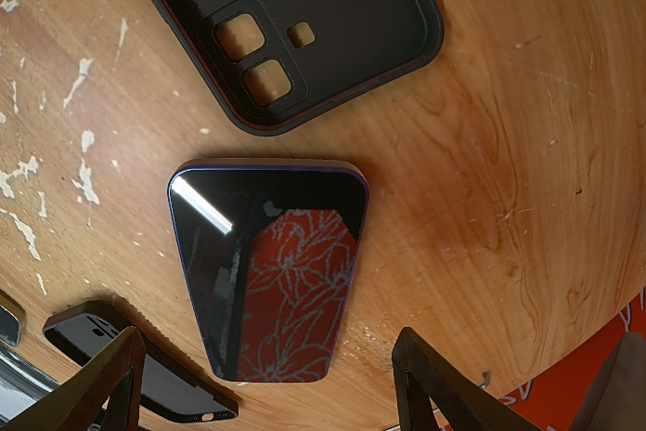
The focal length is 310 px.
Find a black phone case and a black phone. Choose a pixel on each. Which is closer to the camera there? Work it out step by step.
Black phone case: pixel (398, 9), depth ≈ 7.9 cm
Black phone: pixel (279, 241), depth ≈ 11.5 cm
Depths: 7.9 < 11.5
Closer to the camera: black phone case
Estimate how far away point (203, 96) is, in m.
0.10
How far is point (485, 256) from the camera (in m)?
0.14
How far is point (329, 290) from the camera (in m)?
0.13
